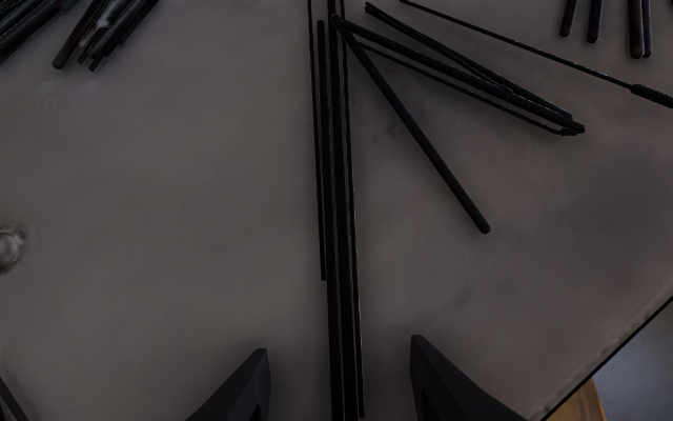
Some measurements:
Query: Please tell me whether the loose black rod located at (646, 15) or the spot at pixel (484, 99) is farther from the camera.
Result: loose black rod located at (646, 15)
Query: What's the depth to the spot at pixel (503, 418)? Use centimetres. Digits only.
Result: 6.4
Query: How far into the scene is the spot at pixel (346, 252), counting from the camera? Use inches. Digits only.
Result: 4.8
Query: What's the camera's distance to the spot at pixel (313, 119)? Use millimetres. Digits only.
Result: 141
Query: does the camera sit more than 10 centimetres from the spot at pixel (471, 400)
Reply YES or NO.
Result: NO
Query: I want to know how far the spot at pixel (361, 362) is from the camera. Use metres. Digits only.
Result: 0.110
